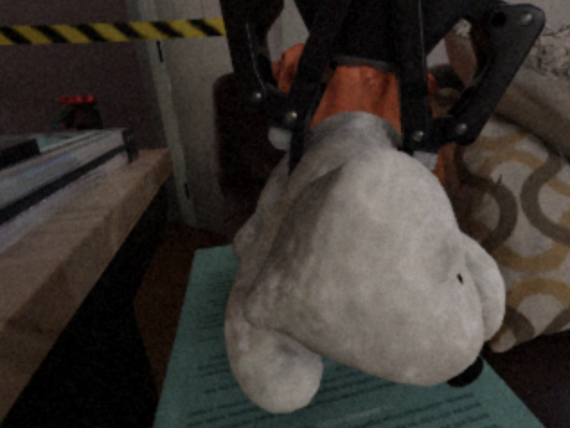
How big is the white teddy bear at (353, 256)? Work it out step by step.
True size ≈ 10.7 cm
Edges: (235, 274), (472, 239)
Size in the image = √((472 − 235)² + (274 − 239)²) = 240 px
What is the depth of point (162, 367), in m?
1.073
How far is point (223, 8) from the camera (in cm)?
15.1
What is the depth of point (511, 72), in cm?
14.4
